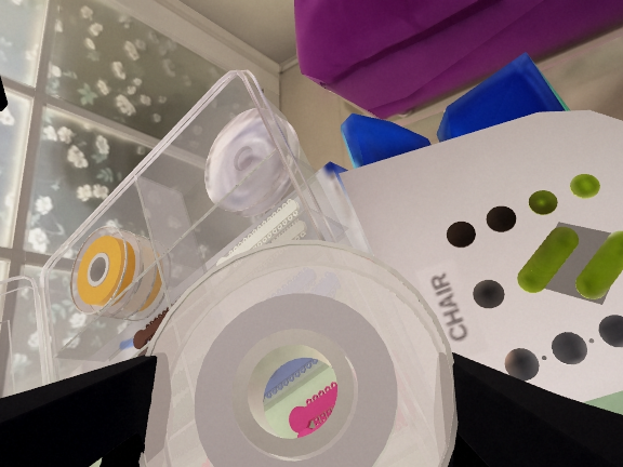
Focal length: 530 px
From the viewpoint, the magenta ligature stick at (302, 417) is farther than the clear spool at (375, 352) by approximately 5.8 inches.
The Euclidean distance from pixel (555, 344) to the magenta ligature stick at (302, 417) measures 4.3 inches.
The z-distance from the camera to pixel (423, 2) is 39.2 inches.
